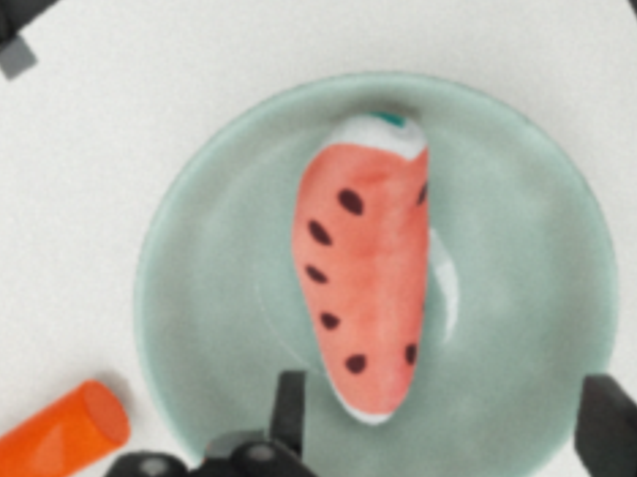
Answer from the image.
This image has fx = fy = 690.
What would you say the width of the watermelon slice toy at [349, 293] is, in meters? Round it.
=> 0.05 meters
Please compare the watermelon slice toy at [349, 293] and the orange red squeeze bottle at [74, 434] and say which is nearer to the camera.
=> the watermelon slice toy
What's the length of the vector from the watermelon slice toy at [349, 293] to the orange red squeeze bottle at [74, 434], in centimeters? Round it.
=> 15 centimeters
